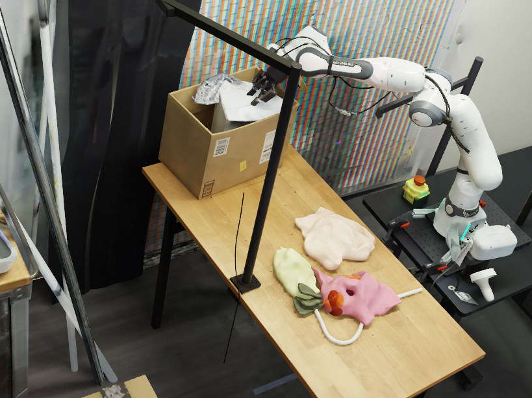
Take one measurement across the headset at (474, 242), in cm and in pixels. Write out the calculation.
Real span ≈ 23.9 cm
Edges: (447, 244), (516, 241)
Apparent span = sqrt((516 - 447)^2 + (244 - 241)^2) = 69 px
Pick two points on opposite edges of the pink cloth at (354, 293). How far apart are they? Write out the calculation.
Real span ≈ 25.1 cm
Edges: (318, 281), (391, 307)
Apparent span = sqrt((391 - 318)^2 + (307 - 281)^2) = 77 px
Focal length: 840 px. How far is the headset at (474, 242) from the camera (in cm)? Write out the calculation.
Distance from the camera = focal length * real span / apparent span = 840 * 23.9 / 69 = 291.0 cm
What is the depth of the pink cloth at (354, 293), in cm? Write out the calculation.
Distance from the camera = focal length * real span / apparent span = 840 * 25.1 / 77 = 273.8 cm
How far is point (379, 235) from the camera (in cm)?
430.0
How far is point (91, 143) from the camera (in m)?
3.085
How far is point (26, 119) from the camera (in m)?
2.239
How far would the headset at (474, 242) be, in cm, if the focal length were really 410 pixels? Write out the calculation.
Distance from the camera = focal length * real span / apparent span = 410 * 23.9 / 69 = 142.0 cm
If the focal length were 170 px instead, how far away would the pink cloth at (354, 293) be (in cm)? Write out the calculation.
Distance from the camera = focal length * real span / apparent span = 170 * 25.1 / 77 = 55.4 cm
